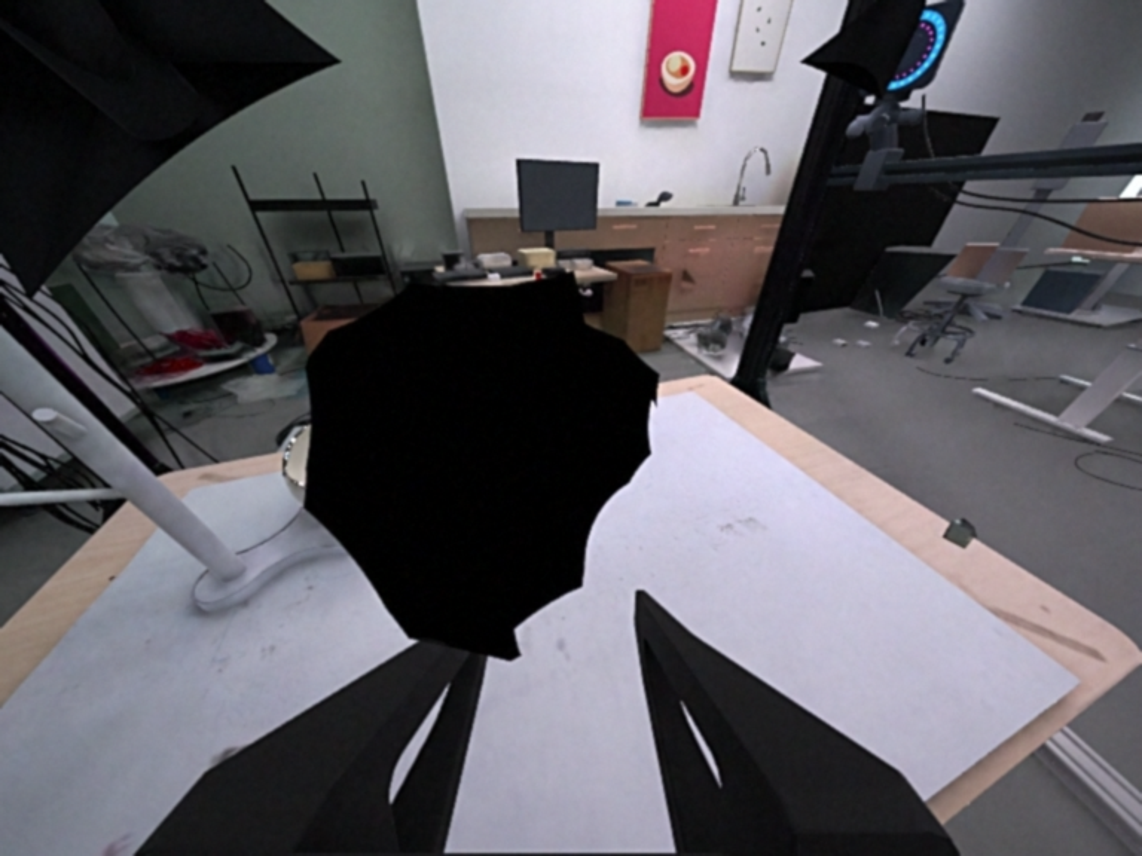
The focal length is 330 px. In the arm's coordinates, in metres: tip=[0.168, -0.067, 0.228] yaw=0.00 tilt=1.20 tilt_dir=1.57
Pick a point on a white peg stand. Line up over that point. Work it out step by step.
White peg stand: pixel (299, 537)
Going straight down, the gripper lands at: (568, 754)
Error right in the image ≈ -0.292 m
Error up in the image ≈ 0.168 m
Image right, in the arm's axes = (cos(yaw), sin(yaw)) = (cos(0.00), sin(0.00)) = (1.000, 0.000)
Image up, in the arm's axes = (-sin(yaw), cos(yaw)) = (0.000, 1.000)
Move = error right × image right + error up × image up = -0.292 × (1.000, 0.000) + 0.168 × (0.000, 1.000) = (-0.292, 0.168) m
Target = tip + move = (0.168, -0.067) + (-0.292, 0.168) = (-0.124, 0.101) m
Length of the move = √((-0.292)² + 0.168²) = 0.337 m
Lined up to begin with (within 0.02 m)? 0.337 ≥ 0.02, so no
